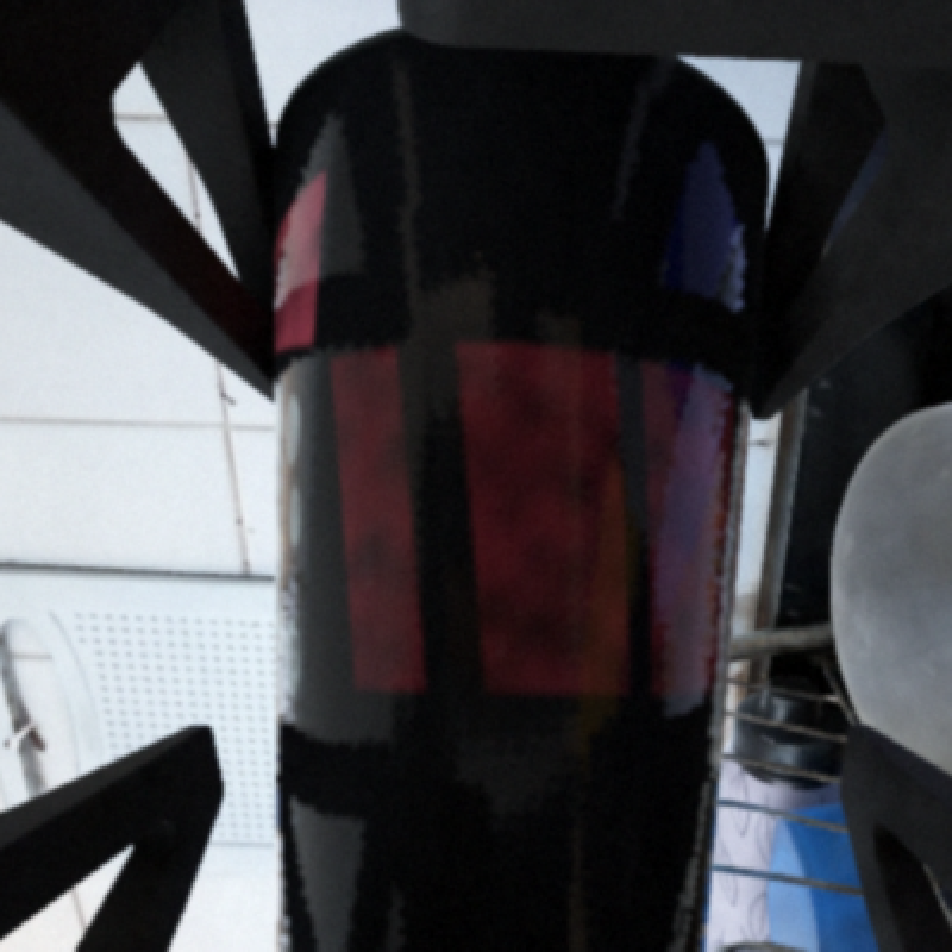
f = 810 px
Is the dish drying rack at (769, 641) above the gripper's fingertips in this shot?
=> yes
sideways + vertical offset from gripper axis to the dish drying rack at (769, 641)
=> 11 cm right, 16 cm down
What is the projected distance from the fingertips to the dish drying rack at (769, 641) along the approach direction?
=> 28 cm
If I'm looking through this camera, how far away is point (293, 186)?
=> 12 cm
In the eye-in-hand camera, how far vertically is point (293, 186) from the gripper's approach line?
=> 9 cm up
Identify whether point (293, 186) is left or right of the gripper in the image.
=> left
